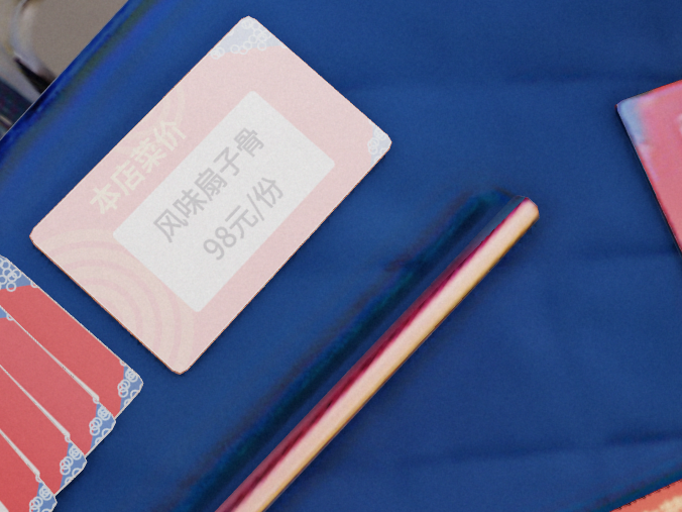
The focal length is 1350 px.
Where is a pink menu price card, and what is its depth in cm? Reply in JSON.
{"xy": [194, 225], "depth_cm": 37.4}
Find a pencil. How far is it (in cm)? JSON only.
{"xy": [407, 329], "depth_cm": 36.7}
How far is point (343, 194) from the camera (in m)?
0.381
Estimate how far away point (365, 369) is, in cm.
36.3
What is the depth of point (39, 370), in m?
0.359
